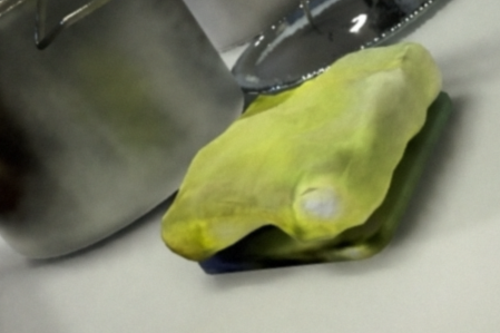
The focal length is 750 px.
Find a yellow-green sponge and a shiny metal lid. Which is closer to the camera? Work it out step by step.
Yellow-green sponge: pixel (385, 118), depth ≈ 15.1 cm
Shiny metal lid: pixel (280, 54), depth ≈ 28.2 cm
Comparison: 15.1 < 28.2
Closer: yellow-green sponge
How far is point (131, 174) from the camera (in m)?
0.212
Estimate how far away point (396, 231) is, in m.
0.147
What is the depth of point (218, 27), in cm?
33.0
